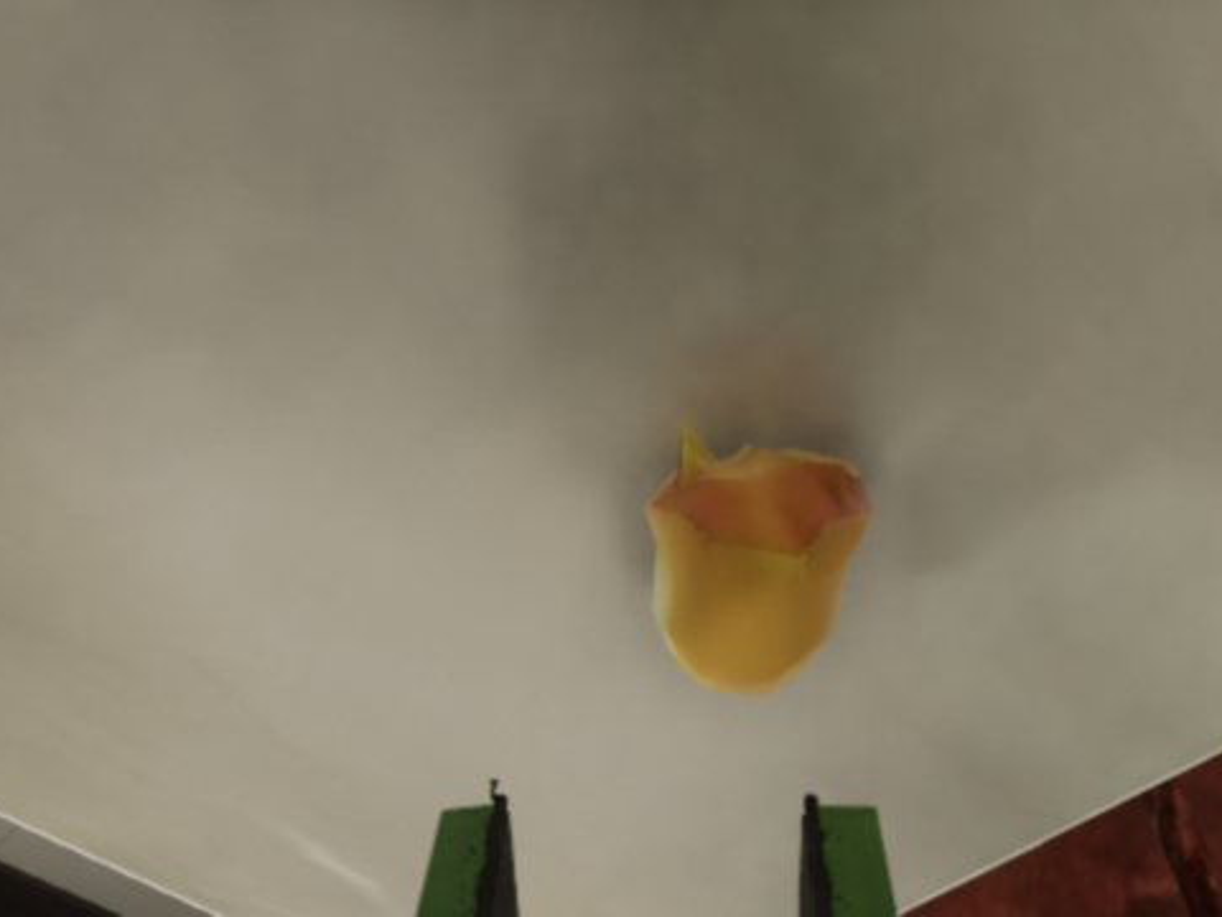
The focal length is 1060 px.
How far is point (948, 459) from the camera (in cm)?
16.4
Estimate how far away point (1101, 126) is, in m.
0.134
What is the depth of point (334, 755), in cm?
20.3
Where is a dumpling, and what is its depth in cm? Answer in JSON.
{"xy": [752, 515], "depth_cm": 14.5}
